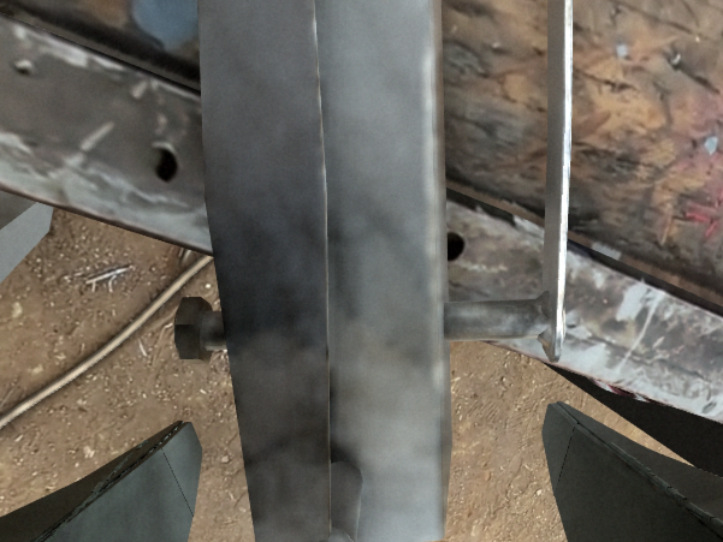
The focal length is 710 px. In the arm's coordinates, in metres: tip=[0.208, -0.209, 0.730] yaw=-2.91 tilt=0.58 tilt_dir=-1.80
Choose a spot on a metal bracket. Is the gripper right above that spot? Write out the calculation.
Metal bracket: at (354, 226)
Where the gripper would land: (197, 153)
Gap right in the image: about -0.003 m
Gap up in the image: about 0.039 m (measured parallel to the ground, though from here the point appears below the landing spot)
Image right, in the arm's axes = (cos(yaw), sin(yaw)) = (cos(-2.91), sin(-2.91)) = (-0.973, -0.230)
Image up, in the arm's axes = (-sin(yaw), cos(yaw)) = (0.230, -0.973)
Move = gap right * image right + gap up * image up = -0.003 * (-0.973, -0.230) + 0.039 * (0.230, -0.973) = (0.012, -0.037) m
Target = tip + move = (0.208, -0.209) + (0.012, -0.037) = (0.220, -0.246) m
Distance to move = sqrt(0.012^2 + (-0.037)^2) = 0.039 m
Lined up (within 0.02 m)? 0.039 >= 0.02, so no
